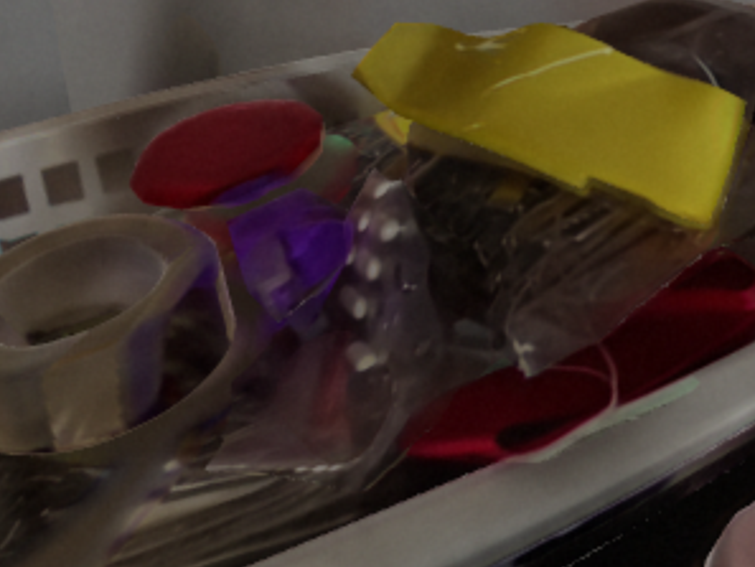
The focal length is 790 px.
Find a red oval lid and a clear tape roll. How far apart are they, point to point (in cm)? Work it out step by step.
Red oval lid: pixel (285, 133), depth ~ 20.4 cm
Clear tape roll: pixel (110, 364), depth ~ 13.2 cm
Gap in the image plane ~ 6.7 cm
Depth gap = 20.4 - 13.2 = 7.2 cm
Straight-line distance = sqrt(gap in the image plane**2 + depth gap**2) = sqrt(6.7**2 + 7.2**2) = 9.8 cm
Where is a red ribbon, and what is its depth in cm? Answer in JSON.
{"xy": [527, 410], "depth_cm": 13.6}
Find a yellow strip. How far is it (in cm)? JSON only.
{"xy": [568, 118], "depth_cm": 17.3}
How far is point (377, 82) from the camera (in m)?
0.185
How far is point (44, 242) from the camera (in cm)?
17.2
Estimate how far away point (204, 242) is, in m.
0.161
